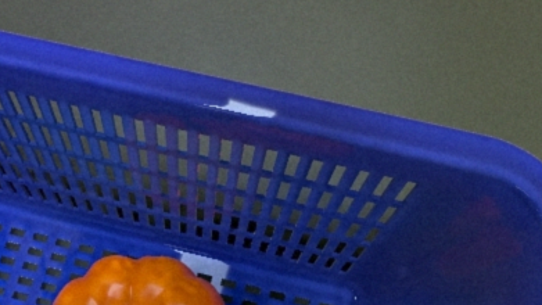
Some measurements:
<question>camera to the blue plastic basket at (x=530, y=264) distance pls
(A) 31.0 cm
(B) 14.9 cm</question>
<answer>B</answer>
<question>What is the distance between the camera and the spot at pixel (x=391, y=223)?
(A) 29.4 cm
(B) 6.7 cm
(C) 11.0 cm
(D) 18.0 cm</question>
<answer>D</answer>
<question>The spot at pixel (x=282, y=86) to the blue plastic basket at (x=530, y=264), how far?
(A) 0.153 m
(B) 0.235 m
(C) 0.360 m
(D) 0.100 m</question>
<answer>A</answer>
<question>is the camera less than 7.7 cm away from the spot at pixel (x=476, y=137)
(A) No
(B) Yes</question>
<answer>A</answer>
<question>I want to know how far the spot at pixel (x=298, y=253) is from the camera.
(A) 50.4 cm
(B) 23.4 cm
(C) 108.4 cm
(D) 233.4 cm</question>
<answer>B</answer>
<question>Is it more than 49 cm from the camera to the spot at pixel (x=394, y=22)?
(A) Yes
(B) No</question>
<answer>B</answer>
